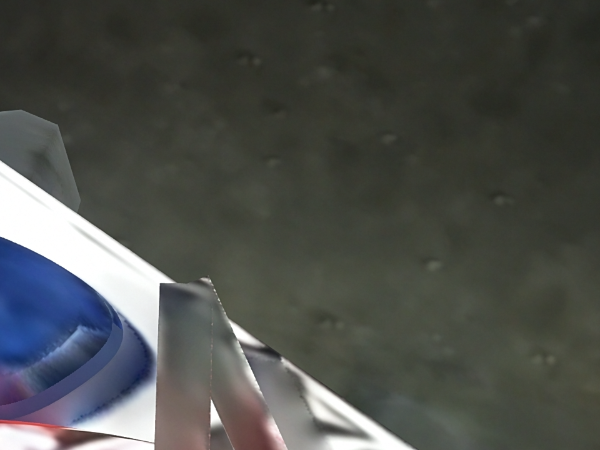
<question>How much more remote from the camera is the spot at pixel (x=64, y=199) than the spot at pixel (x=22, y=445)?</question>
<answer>How much farther the spot at pixel (x=64, y=199) is than the spot at pixel (x=22, y=445) from the camera: 1.8 feet.</answer>
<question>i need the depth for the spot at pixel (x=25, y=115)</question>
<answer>The distance between the lens and the spot at pixel (x=25, y=115) is 7.8 feet.</answer>
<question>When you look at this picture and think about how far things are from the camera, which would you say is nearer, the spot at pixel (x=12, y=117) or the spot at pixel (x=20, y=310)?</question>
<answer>Between the spot at pixel (x=12, y=117) and the spot at pixel (x=20, y=310), the one that comes first in depth is the spot at pixel (x=20, y=310).</answer>
